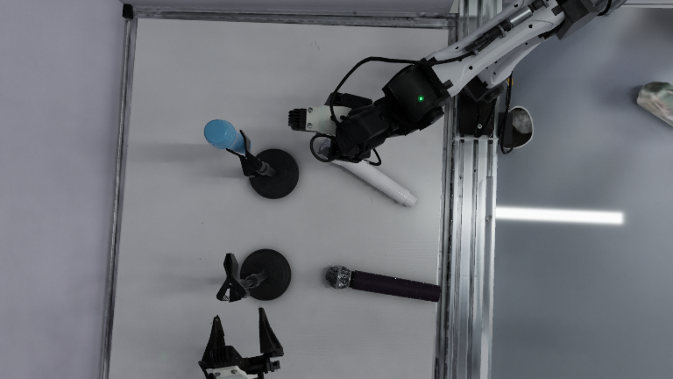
- Tell me whether the blue microphone near [230, 140] is closer to the camera than the purple glitter microphone near [387, 285]. Write 1 for yes and 0 for no.
- 1
- i need the depth for the surface at [606, 266]
- 112.5 centimetres
- So how far away from us is the black microphone stand near [272, 164] in this picture?
- 116.4 centimetres
- distance the black microphone stand near [272, 164] and the blue microphone near [230, 140]
- 33.0 centimetres
- What's the range from the camera to the white microphone near [377, 180]?
- 113.1 centimetres
- the depth at the surface at [186, 303]?
- 117.8 centimetres
- Given 200 centimetres, is the surface at [274, 251] nearer the camera than that? Write 1 for yes and 0 for no.
- 1
- Estimate the distance from the camera to the surface at [139, 123].
- 121.0 centimetres
